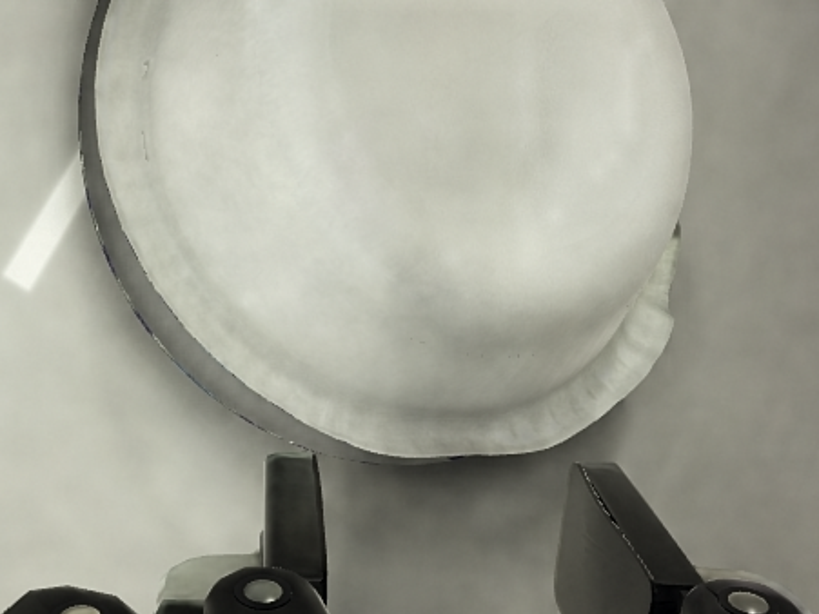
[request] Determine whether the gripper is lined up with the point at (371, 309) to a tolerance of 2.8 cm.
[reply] yes
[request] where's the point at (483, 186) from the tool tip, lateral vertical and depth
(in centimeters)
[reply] right by 2.0, up by 3.4, forward by 8.1
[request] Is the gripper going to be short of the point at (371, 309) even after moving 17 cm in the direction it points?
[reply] no
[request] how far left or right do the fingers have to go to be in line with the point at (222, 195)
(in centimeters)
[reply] left by 3.1
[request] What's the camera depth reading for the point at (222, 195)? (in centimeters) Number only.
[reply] 23.8
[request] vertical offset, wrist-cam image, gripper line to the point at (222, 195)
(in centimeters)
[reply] up by 3.2
